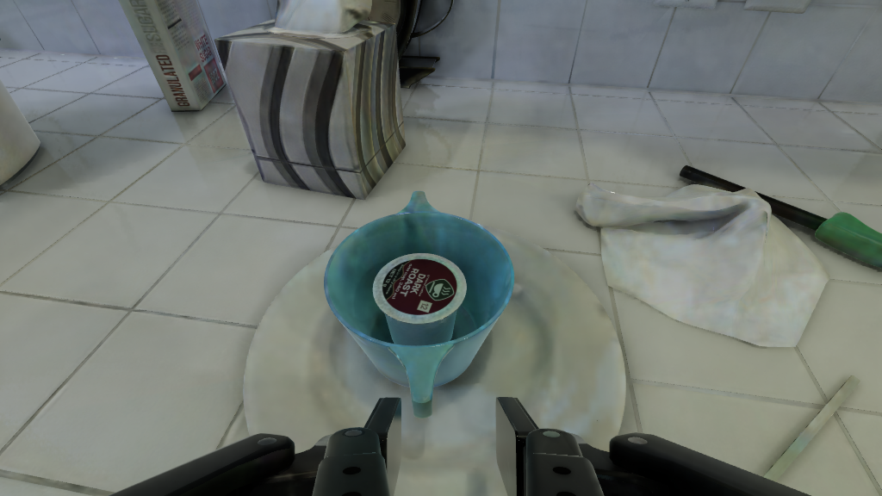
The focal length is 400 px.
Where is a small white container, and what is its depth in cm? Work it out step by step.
Position in the image: (424, 282)
Edge pixels: (374, 299), (463, 299)
Size in pixels = 463 - 374 = 89 px
Real size ≈ 4.6 cm
Depth = focal length * real size / size in pixels = 400 * 4.6 / 89 = 20.7 cm
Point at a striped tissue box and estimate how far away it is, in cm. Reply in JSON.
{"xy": [310, 101], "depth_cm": 31.8}
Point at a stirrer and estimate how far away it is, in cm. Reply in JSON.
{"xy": [854, 381], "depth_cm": 23.8}
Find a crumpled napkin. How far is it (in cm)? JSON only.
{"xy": [693, 282], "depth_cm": 29.1}
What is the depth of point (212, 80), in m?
0.547
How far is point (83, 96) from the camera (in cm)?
55.4
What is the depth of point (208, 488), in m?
0.074
